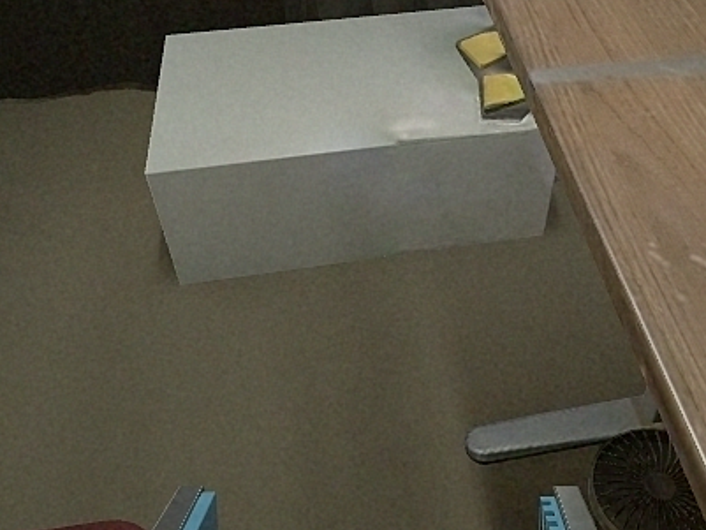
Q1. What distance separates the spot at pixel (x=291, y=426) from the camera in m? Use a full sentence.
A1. The spot at pixel (x=291, y=426) sits 1.36 m from the camera.

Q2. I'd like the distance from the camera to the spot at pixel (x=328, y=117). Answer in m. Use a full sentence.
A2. The distance from the camera to the spot at pixel (x=328, y=117) is 1.45 m.

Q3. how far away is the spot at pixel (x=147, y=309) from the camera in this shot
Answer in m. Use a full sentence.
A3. From the viewpoint of this photo, the spot at pixel (x=147, y=309) is 1.55 m away.

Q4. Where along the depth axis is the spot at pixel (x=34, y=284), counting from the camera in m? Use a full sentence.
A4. Along the camera's viewing axis, the spot at pixel (x=34, y=284) is 1.61 m out.

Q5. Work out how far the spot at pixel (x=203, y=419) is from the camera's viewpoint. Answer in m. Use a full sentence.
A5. By my estimate, the spot at pixel (x=203, y=419) is 1.38 m from the camera.

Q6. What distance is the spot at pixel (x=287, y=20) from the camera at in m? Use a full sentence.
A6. The spot at pixel (x=287, y=20) is at a depth of 1.99 m.

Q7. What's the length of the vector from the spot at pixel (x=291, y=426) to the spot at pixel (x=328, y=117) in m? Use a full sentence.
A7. The actual distance between the spot at pixel (x=291, y=426) and the spot at pixel (x=328, y=117) is close to 0.56 m.

